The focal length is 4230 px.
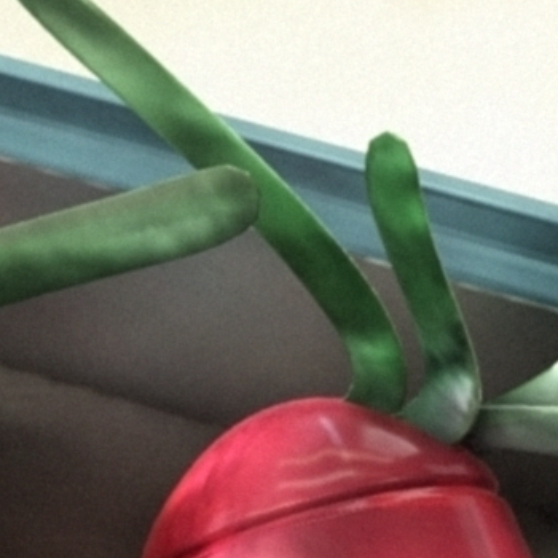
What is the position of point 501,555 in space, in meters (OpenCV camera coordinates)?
(0.027, 0.034, 0.513)

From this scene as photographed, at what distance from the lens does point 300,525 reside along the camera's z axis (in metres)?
0.506

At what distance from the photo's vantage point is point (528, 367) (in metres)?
0.551

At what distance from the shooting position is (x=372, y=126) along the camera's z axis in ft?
5.047

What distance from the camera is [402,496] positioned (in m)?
0.509

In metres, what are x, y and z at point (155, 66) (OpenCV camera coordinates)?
(-0.014, -0.025, 0.491)

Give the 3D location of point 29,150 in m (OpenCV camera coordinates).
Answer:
(-0.033, -0.017, 0.557)

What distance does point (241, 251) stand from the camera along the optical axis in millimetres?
555

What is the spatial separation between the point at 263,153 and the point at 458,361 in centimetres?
5.4

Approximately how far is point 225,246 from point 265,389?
0.079 ft

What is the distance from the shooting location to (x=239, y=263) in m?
0.556

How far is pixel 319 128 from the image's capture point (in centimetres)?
153.7

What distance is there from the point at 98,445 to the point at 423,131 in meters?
0.971

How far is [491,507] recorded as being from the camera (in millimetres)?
517

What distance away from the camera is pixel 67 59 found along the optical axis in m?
1.555
